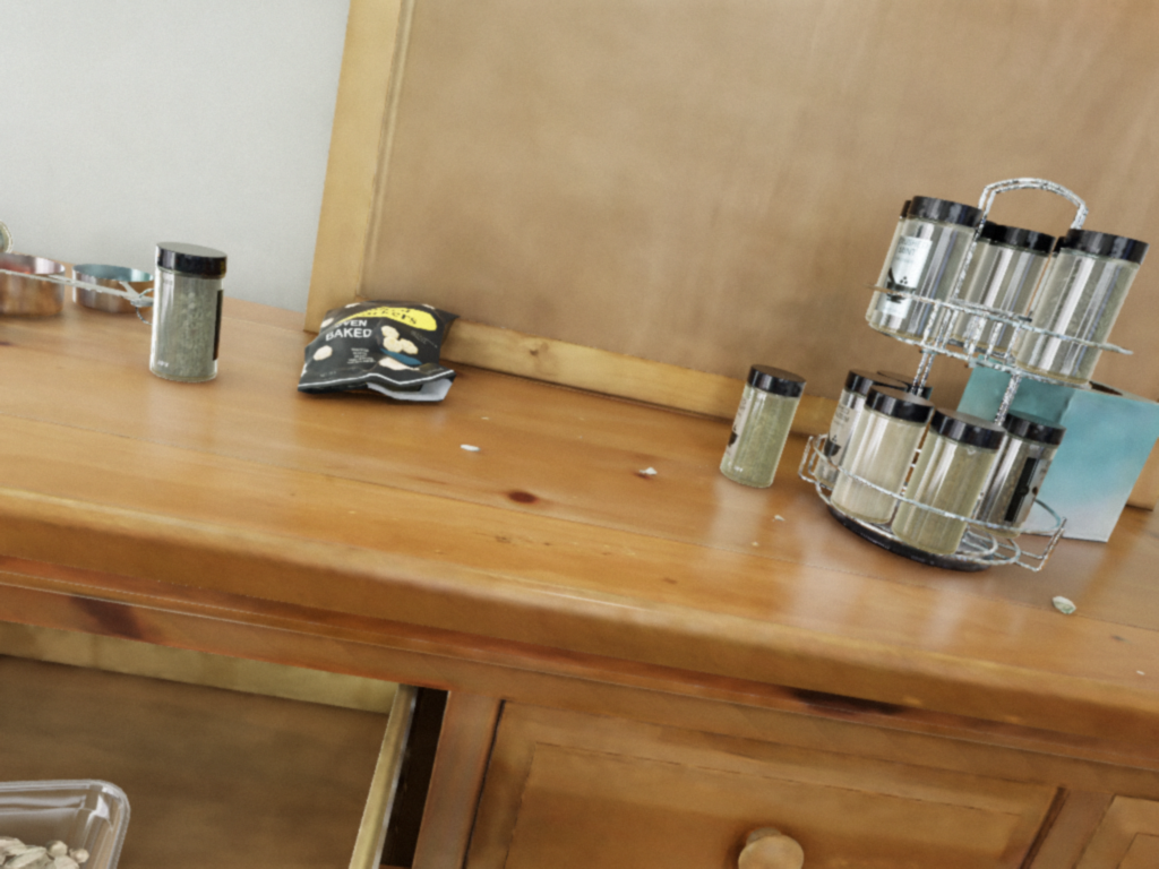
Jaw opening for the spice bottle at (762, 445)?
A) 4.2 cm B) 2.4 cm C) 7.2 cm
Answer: A
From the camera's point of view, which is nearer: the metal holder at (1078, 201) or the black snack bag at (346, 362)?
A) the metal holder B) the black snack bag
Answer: A
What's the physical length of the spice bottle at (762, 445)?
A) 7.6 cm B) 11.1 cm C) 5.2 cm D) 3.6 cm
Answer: A
